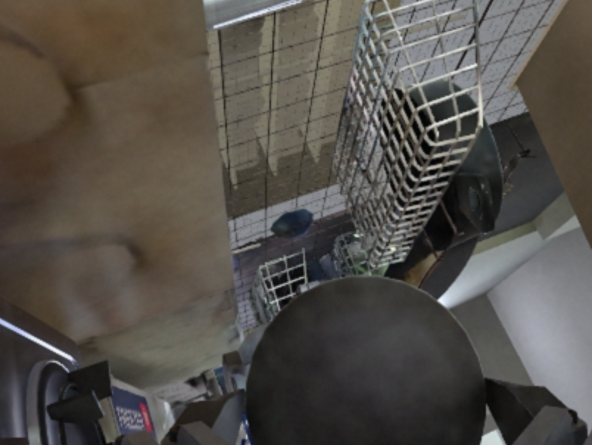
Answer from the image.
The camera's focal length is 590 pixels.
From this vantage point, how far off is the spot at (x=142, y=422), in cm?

116.3 cm

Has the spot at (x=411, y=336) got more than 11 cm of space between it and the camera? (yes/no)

Yes

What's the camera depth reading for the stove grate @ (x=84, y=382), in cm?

64.5 cm

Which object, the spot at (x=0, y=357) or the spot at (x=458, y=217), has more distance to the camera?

The spot at (x=458, y=217)

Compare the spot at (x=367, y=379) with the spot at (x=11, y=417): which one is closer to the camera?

The spot at (x=367, y=379)

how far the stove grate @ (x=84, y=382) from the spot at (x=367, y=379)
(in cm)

51.9 cm

